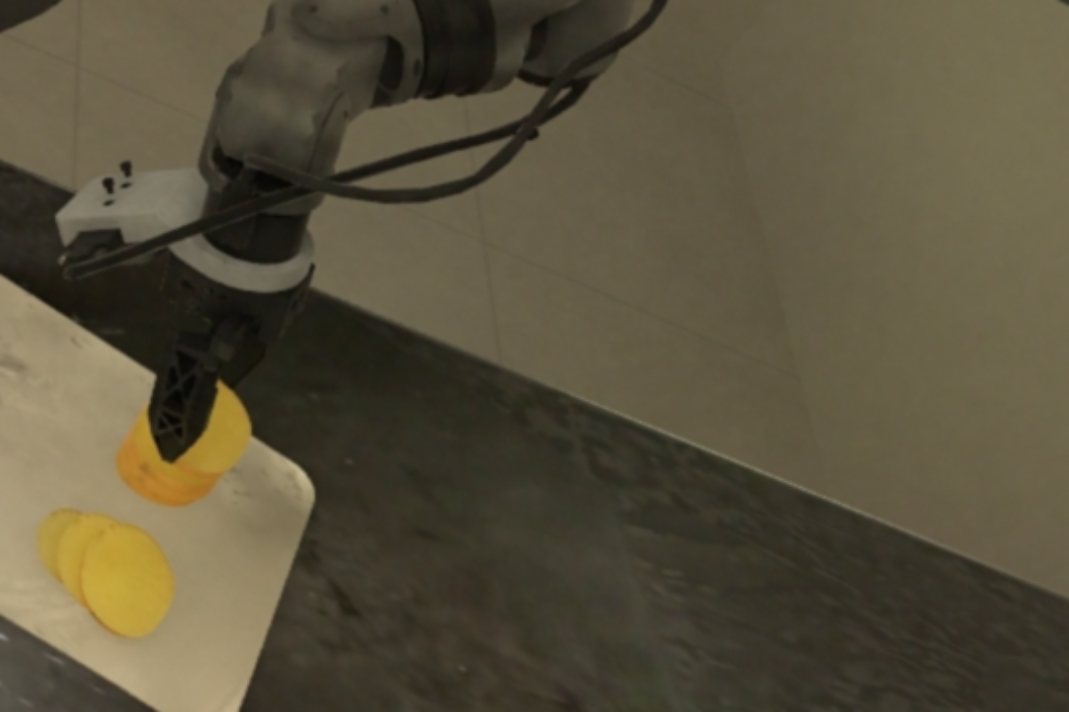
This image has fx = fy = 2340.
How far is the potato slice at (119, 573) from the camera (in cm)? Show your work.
Real size: about 5.0 cm
Opposite edges: (89, 543), (162, 616)
Size in pixels = sqrt((162 - 89)^2 + (616 - 543)^2) = 103 px
Depth = focal length * real size / size in pixels = 2340 * 5.0 / 103 = 113.6 cm
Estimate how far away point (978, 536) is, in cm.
287.9
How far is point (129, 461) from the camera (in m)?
1.166
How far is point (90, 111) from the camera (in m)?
2.809
